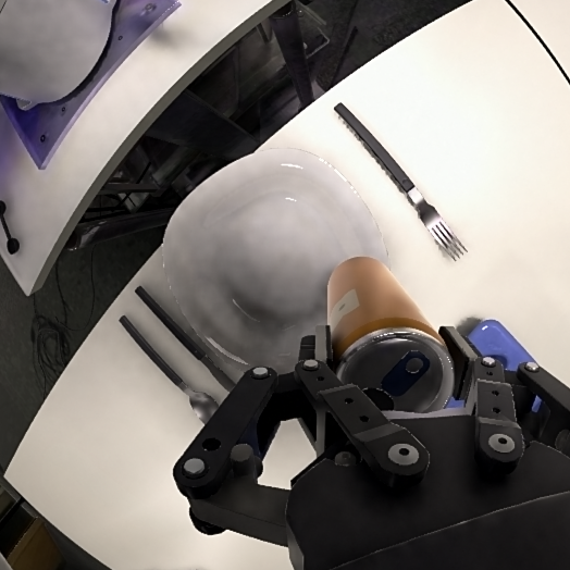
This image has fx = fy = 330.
Q: I want to know how far the fork at (431, 212) is from the camera. In m, please.
A: 0.304
Q: Range to the knife at (176, 331)? In m, please.
A: 0.371
Q: From the camera, how far is point (198, 404)? In m, please.
A: 0.405
